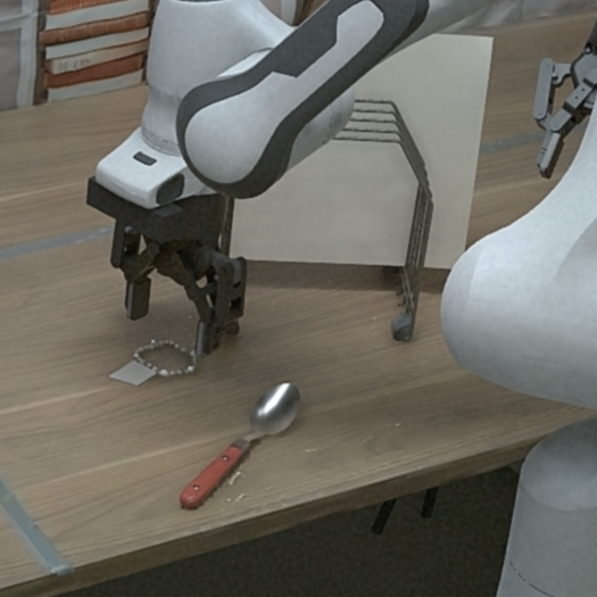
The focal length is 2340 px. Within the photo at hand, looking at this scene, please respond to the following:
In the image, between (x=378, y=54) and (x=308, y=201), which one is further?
(x=308, y=201)

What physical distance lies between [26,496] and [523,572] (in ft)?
1.544

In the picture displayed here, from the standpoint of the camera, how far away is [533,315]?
155.6cm

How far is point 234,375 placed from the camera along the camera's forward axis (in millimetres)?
2124

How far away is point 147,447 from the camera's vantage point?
2.014m

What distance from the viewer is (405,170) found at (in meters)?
2.209

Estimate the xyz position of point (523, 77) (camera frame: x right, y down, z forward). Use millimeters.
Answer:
(262, -257, 2727)

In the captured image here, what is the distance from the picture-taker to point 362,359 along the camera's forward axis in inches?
85.40

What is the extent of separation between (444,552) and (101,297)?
4.207ft

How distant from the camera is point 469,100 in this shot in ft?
7.137

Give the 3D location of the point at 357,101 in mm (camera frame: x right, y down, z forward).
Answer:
(54, -181, 2155)

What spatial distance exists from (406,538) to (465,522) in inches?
4.06

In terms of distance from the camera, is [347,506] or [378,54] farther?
[347,506]

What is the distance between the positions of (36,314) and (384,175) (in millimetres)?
352

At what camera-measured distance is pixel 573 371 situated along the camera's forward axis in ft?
5.122

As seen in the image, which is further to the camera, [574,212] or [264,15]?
[264,15]

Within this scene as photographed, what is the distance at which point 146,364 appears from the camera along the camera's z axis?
2126mm

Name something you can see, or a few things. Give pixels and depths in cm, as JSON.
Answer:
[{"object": "dark wire rack", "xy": [408, 147], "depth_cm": 214.0}, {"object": "red handled utensil", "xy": [279, 419], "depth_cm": 206.1}]
